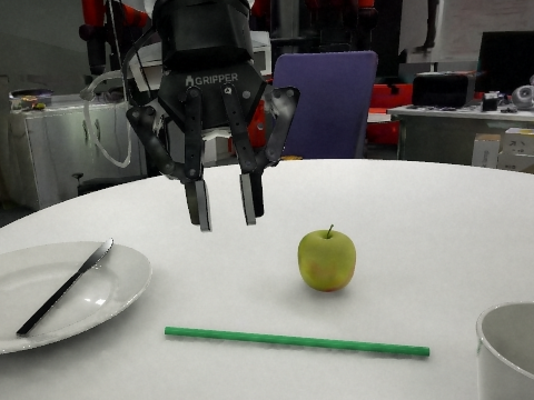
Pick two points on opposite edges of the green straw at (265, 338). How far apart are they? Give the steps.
Real span ≈ 24.9 cm
Opposite edges: (164, 330), (429, 351)
Apparent span = √((429 - 164)² + (351 - 330)²) = 266 px
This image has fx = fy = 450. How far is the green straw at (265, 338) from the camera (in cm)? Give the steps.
Distance = focal length · real span / apparent span = 450 · 24.9 / 266 = 42.1 cm
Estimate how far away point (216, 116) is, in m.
0.332
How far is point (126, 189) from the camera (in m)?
1.006
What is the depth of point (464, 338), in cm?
42.7
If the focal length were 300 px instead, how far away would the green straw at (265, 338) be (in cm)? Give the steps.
Distance = focal length · real span / apparent span = 300 · 24.9 / 266 = 28.1 cm
